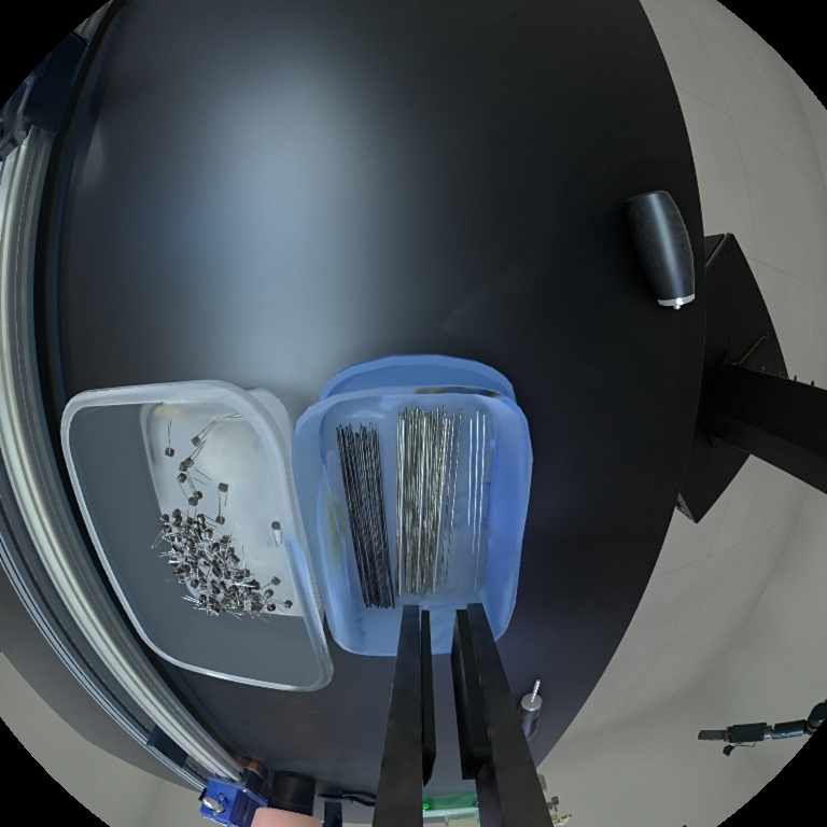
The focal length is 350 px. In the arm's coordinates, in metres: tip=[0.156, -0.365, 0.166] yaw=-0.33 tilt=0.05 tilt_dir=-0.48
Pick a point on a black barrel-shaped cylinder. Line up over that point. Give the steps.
Black barrel-shaped cylinder: pixel (659, 251)
Where the gripper would land: (424, 514)
Gap right in the picture: about 0.095 m
Gap up in the picture: about 0.117 m
Picture right, in the arm's axes = (cos(yaw), sin(yaw)) = (cos(-0.33), sin(-0.33)) = (0.946, -0.324)
Picture up, in the arm's axes = (-sin(yaw), cos(yaw)) = (0.324, 0.946)
Move = gap right * picture right + gap up * picture up = 0.095 * (0.946, -0.324) + 0.117 * (0.324, 0.946) = (0.128, 0.080) m
New position = tip + move = (0.156, -0.365) + (0.128, 0.080) = (0.284, -0.285) m
Length of the move = sqrt(0.128^2 + 0.080^2) = 0.151 m
Lined up to begin with (within 0.02 m)? 0.151 >= 0.02, so no
